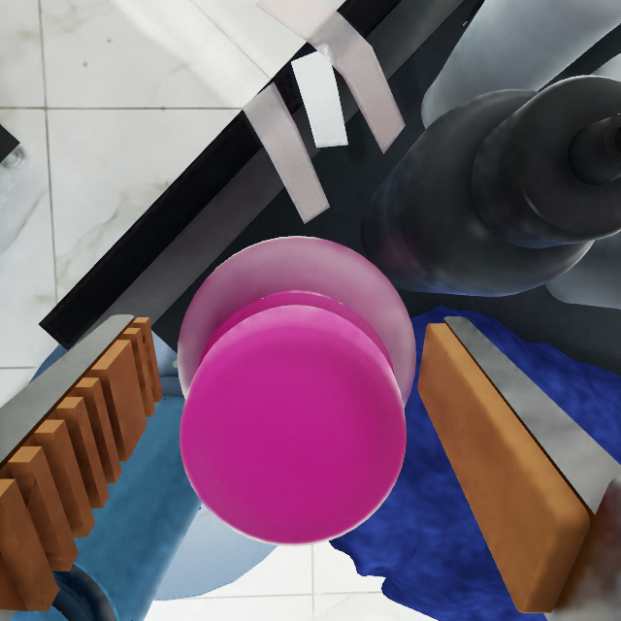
After a 80 millimeters push forward along its pointing axis, is the end effector still shy of the surface at (211, 263)? Format: JSON
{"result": true}

After a 45 millimeters push forward along its pointing axis, is the end effector still shy of the surface at (482, 68)? Format: JSON
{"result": true}

After a 27 millimeters push forward along its pointing axis, is the end effector still shy of the surface at (418, 541)? Format: JSON
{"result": true}

Where is the surface at (418, 541) vertically relative to where my hand is pointing, in the wrist camera image? In mm, please. Format: JSON Use signs: + is up.
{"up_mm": -135}

What's the left-right and up-down distance between where the gripper is pointing and the surface at (482, 68)? In mm, please. Format: JSON Count right and up as positive.
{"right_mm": 64, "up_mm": 57}

am I lined up on the surface at (211, 263) to within 35 millimeters
Format: JSON
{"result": false}

can u tell if the surface at (418, 541) is left or right of gripper
Format: JSON
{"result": "right"}

